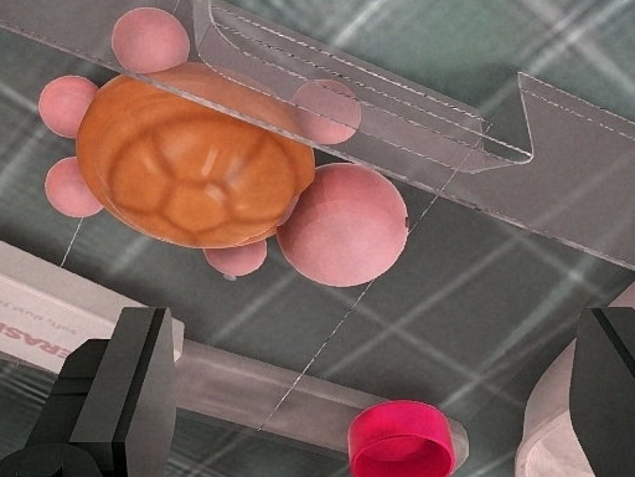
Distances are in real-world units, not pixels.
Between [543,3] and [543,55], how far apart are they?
0.01 meters

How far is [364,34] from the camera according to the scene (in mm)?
204

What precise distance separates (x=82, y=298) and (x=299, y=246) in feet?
0.21

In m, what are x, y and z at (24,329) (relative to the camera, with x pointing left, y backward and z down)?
(0.075, -0.234, 0.023)

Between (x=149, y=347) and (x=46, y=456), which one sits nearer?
(x=46, y=456)

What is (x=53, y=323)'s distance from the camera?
233 mm

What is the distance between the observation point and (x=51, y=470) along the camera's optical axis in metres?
0.10

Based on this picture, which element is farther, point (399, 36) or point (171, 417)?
point (399, 36)

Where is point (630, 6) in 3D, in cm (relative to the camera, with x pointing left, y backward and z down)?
(-6.9, -20.2, -5.1)

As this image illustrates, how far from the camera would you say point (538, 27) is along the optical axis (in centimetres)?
20.5

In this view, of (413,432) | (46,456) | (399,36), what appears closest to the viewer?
(46,456)

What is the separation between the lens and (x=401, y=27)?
20.4 centimetres

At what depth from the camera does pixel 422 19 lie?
0.664 ft

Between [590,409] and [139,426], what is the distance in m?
0.07

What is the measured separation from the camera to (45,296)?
0.743ft

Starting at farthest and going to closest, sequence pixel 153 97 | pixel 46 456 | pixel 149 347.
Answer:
pixel 153 97
pixel 149 347
pixel 46 456

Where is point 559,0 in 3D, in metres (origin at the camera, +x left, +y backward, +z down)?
(-0.053, -0.201, -0.052)

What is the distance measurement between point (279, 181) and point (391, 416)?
107 mm

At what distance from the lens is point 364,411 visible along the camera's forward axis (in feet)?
0.92

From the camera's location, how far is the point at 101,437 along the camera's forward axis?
4.27 inches

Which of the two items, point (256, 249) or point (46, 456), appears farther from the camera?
point (256, 249)

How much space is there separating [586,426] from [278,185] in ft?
0.27

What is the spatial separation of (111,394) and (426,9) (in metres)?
0.12
